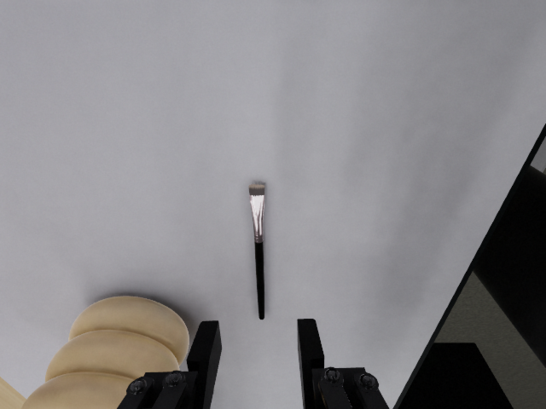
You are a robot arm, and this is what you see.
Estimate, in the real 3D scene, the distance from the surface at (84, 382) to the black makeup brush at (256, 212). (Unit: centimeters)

Straight line: 16.3 cm.

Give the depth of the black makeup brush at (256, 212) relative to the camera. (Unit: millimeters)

Somewhere near 200 mm.

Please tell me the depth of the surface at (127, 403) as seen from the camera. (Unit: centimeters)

I'd say 8.3 cm.

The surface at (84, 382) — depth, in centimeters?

19.5 cm or so.

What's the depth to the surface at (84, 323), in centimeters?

Estimated at 23.7 cm.

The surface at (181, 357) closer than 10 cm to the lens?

No

